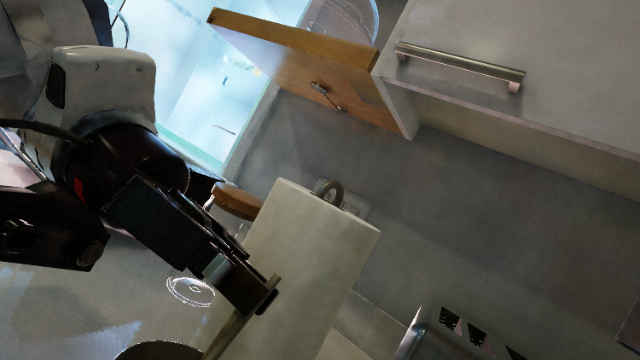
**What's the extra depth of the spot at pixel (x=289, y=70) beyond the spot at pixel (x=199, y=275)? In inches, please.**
Depth difference is 20.8 inches.

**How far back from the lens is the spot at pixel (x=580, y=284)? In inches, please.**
Around 23.4 inches.

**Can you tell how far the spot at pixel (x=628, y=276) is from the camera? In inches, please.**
Depth: 22.4 inches.

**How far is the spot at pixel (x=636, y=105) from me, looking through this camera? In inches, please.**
Maybe 14.1 inches.

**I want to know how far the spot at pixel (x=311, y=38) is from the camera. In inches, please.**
Depth: 22.2 inches.

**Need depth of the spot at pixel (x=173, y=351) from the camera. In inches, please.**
Roughly 8.6 inches.

